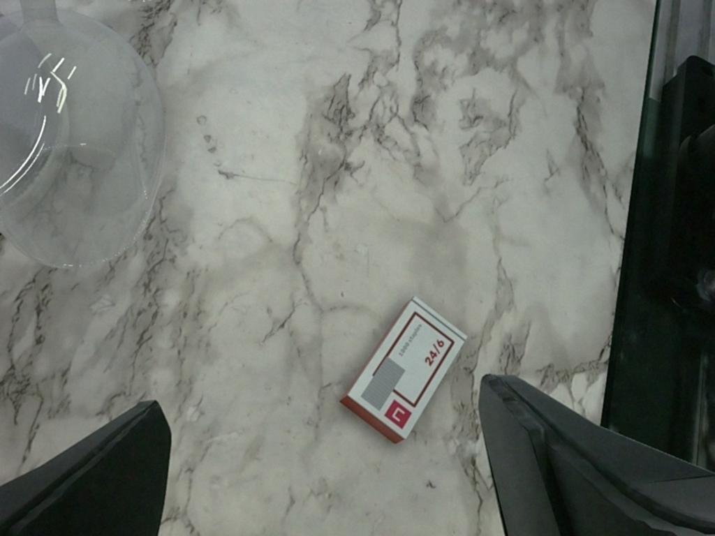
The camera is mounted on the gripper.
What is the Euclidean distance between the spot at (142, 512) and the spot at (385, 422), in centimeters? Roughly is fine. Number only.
25
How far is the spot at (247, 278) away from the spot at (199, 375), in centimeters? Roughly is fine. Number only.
6
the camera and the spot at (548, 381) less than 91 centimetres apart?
Yes
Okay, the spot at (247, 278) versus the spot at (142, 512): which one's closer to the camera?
spot at (142, 512)
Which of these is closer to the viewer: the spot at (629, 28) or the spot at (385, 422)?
spot at (385, 422)
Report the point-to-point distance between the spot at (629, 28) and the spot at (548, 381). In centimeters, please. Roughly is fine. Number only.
31
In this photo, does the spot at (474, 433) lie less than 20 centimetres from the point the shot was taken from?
No
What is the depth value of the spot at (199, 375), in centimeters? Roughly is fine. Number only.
36
